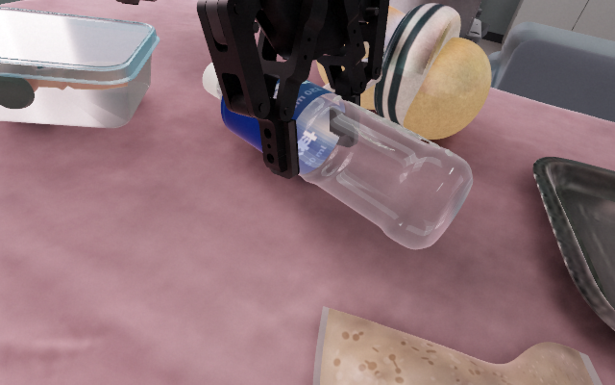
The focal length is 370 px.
Query: Depth-wise, which is further back, the clear plastic bottle seen at (428, 179) or the surface at (300, 215)?
Result: The surface at (300, 215).
Query: What depth does the camera see the surface at (209, 371) at, in cm?
Result: 15.3 centimeters.
Query: how far away is the surface at (601, 240) from the camera in this shot
Answer in cm.
Result: 25.7 centimeters.
Query: Depth of the surface at (346, 61) from the viewer, in cm?
Result: 23.7 centimeters.
Query: I'm trying to tell which is farther from the camera, the surface at (486, 156) or the surface at (83, 230).
Result: The surface at (486, 156).
Query: How far does the surface at (305, 346) lie from the point of view of this shot, in cm?
Result: 16.8 centimeters.
